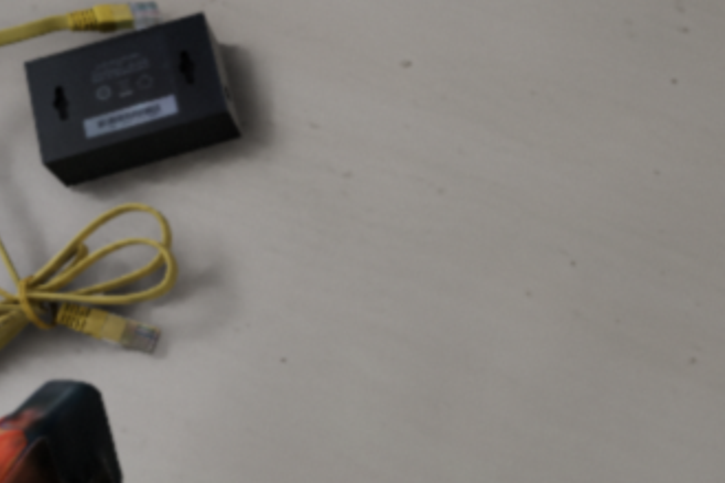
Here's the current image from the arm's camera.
**Give an estimate of the overall length of the black network box located at (172, 78).**
approximately 85 mm

**Can the hand, opened 30 mm, get around the black network box located at (172, 78)?**
no

**At what distance from the camera does the yellow ethernet cable located at (29, 298) appear?**
approximately 344 mm

